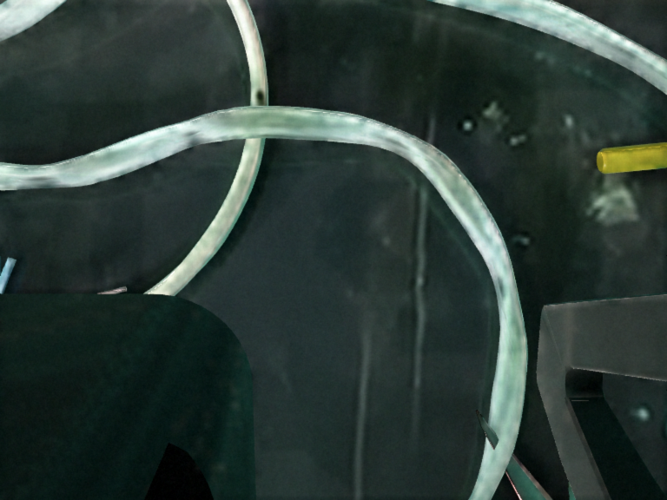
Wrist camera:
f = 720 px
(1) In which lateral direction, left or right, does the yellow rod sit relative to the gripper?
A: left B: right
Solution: B
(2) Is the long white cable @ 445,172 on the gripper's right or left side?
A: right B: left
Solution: A
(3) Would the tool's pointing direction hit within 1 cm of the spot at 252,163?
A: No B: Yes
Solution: A
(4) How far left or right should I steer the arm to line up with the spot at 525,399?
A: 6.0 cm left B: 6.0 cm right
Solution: B
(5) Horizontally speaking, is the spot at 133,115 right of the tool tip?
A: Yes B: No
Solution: B
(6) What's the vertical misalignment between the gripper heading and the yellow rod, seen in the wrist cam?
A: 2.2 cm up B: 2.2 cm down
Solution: A
